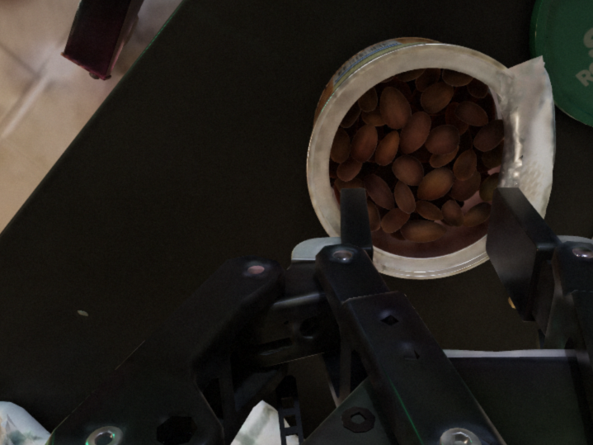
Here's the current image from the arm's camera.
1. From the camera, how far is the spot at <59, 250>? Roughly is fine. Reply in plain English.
The distance between the camera and the spot at <59, 250> comes out to 29 centimeters.
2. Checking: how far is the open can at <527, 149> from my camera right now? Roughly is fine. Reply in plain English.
As far as I can tell, the open can at <527, 149> is 19 centimeters from the camera.
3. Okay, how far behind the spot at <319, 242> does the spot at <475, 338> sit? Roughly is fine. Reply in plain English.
The depth of the spot at <475, 338> minus the depth of the spot at <319, 242> comes out to 16 centimeters.
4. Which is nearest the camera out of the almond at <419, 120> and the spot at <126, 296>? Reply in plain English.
The almond at <419, 120> and the spot at <126, 296> differ in depth, and the closer of them is the almond at <419, 120>.
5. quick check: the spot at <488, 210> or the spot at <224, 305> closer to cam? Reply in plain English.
Comparing the spot at <488, 210> with the spot at <224, 305>, the nearer to the camera is the spot at <224, 305>.
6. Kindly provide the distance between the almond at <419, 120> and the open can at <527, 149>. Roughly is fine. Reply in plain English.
The 3D distance between the almond at <419, 120> and the open can at <527, 149> comes to 4 centimeters.
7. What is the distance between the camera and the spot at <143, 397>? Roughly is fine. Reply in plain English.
The distance between the lens and the spot at <143, 397> is 9 centimeters.
